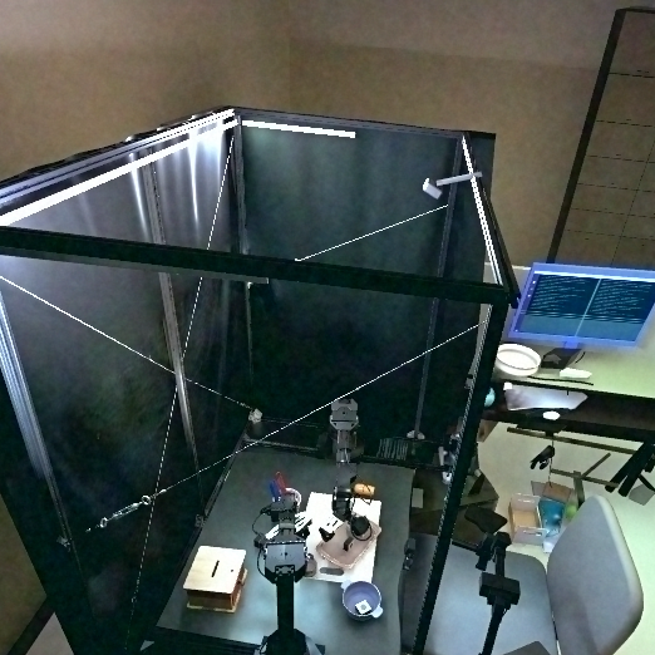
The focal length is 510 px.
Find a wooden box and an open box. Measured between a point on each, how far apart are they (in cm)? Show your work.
Wooden box: pixel (208, 572), depth ≈ 155.5 cm
Open box: pixel (518, 518), depth ≈ 294.9 cm
Gap in the image plane ≈ 135.4 cm
Depth gap = 294.9 − 155.5 = 139.4 cm
Straight-line distance = √(gap in the image plane² + depth gap²) = √(135.4² + 139.4²) = 194.3 cm
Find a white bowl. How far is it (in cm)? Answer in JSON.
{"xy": [522, 359], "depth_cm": 255.9}
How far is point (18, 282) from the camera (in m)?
0.857
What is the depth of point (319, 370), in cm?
222.1
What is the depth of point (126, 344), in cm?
120.5
